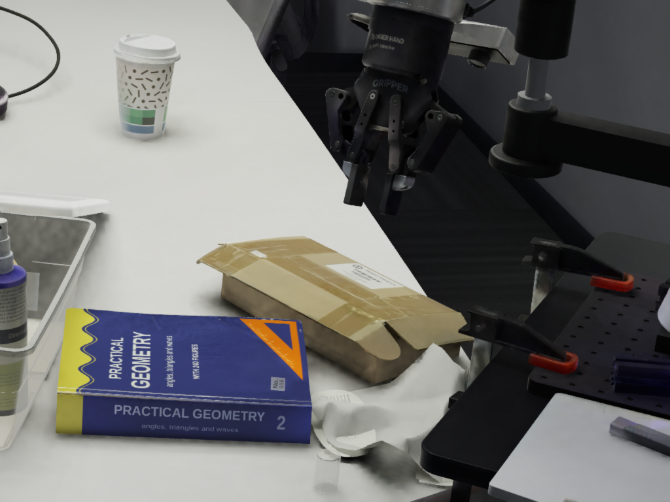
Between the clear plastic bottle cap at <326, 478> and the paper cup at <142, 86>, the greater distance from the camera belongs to the paper cup.
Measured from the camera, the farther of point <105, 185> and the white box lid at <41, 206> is point <105, 185>.
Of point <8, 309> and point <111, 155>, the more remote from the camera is point <111, 155>.
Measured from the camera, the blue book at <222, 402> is 176 cm away.
